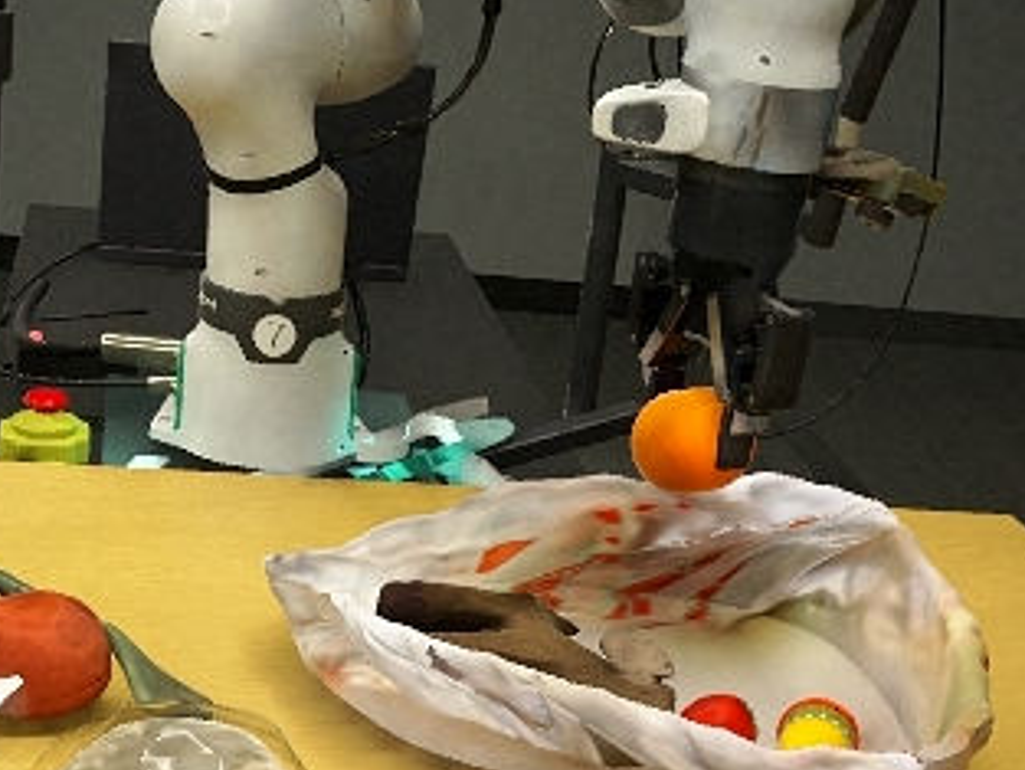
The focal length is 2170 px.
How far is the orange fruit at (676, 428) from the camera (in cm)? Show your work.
Actual size: about 6.1 cm
Opposite edges: (664, 393), (698, 490)
Size in the image = sqrt((698 - 664)^2 + (490 - 393)^2) = 103 px
Depth = focal length * actual size / size in the image = 2170 * 6.1 / 103 = 128.5 cm
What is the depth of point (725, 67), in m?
1.172
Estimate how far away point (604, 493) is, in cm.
147.3
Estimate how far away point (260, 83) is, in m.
1.614
